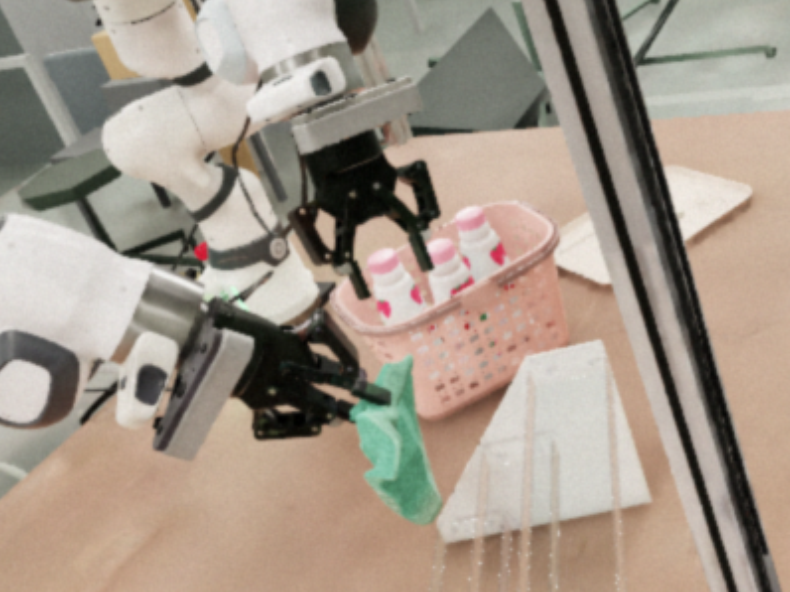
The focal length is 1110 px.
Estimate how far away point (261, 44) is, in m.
1.017
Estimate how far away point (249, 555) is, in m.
1.320
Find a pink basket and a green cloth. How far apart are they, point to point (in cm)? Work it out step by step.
Pink basket: at (429, 404), depth: about 142.3 cm
Green cloth: at (388, 444), depth: about 96.6 cm
Difference across the image: about 2.6 cm
Depth difference = 142.3 - 96.6 = 45.7 cm
Total distance = sqrt(difference across the image^2 + depth difference^2) = sqrt(2.6^2 + 45.7^2) = 45.8 cm
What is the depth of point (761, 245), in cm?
158.6
